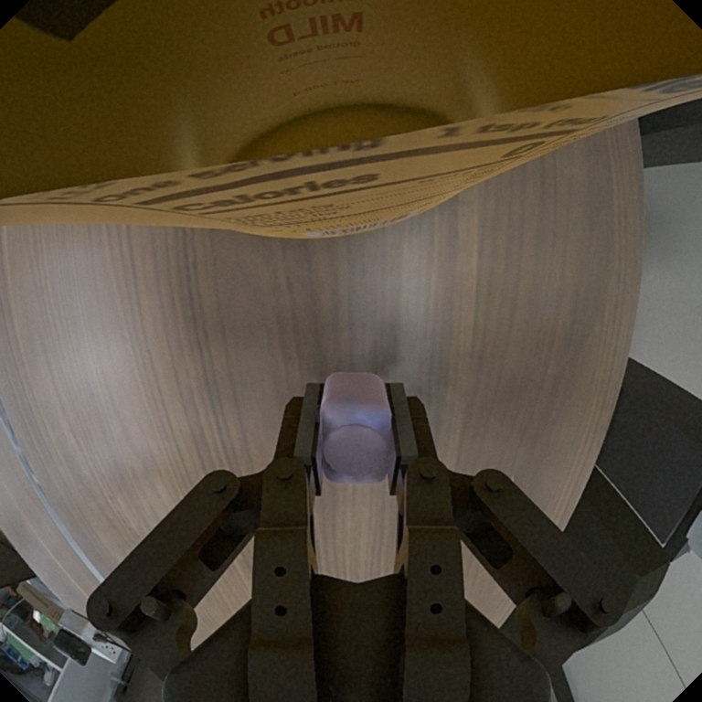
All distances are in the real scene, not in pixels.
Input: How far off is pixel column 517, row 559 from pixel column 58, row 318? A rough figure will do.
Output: Roughly 24cm.
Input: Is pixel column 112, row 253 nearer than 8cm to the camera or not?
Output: No.
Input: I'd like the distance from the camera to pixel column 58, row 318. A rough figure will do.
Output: Roughly 14cm.
